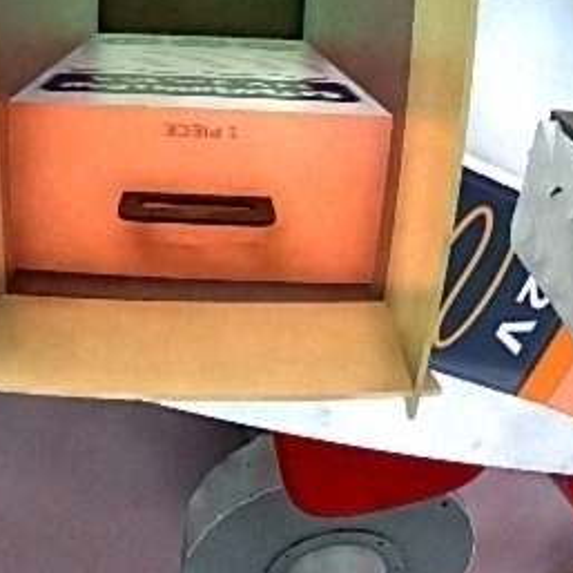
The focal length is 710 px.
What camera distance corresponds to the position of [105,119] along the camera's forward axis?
0.610ft

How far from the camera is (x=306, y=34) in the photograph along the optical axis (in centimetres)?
34.4

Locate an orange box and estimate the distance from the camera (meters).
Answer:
[132, 150], 0.191 meters

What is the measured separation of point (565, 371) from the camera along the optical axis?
0.413m

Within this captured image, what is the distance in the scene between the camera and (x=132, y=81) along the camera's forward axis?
218 mm

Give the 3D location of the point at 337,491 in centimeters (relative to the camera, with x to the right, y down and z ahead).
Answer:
(7.7, 28.4, 96.1)

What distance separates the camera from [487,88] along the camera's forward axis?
1.259ft

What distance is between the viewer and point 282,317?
0.193 m

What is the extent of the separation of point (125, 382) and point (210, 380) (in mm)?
18

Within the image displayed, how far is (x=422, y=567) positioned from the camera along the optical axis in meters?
1.271

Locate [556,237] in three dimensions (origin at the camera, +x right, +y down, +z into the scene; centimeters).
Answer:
(2.6, -0.4, 6.6)

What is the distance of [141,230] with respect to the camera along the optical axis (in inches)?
7.95
